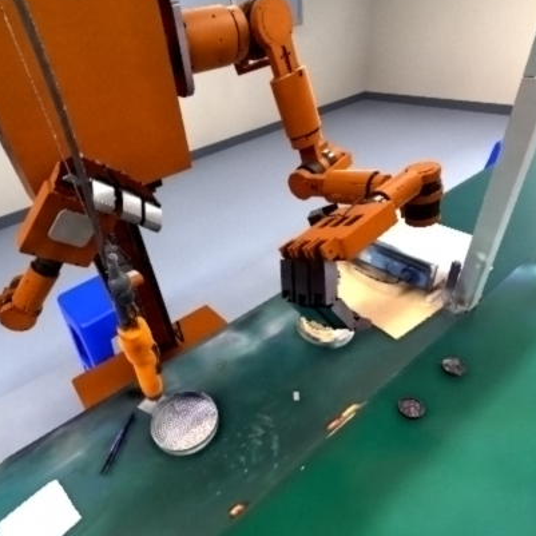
### Wider than 7 centimeters? I mean the round grey screw tray at (x=183, y=403). Answer yes or no.
yes

### dist the white paper sheet at (x=44, y=516) to the round grey screw tray at (x=183, y=403) (centimeters)? A rough figure will do. Number only.
26

